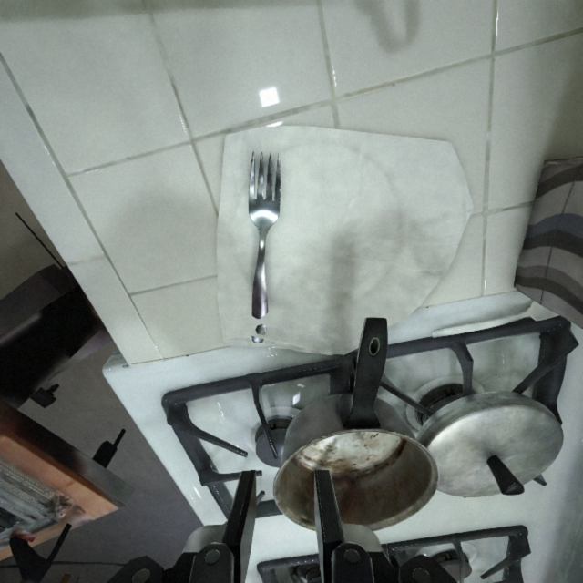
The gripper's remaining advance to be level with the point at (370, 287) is 14.9 cm.
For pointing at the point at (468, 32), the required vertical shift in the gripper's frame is up.
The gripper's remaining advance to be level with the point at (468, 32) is 7.9 cm.
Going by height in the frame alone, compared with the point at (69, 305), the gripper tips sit lower.
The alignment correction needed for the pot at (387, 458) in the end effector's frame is 11.9 cm right and 12.5 cm down.
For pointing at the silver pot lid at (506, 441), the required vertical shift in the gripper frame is down.
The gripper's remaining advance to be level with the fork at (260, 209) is 12.1 cm.
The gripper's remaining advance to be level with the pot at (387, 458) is 21.5 cm.
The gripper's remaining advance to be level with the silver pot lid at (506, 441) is 17.3 cm.
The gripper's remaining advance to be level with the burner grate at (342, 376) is 18.5 cm.
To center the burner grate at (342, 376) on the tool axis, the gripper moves 5.8 cm right and 1.3 cm down.
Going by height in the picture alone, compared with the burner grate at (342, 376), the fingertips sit lower.
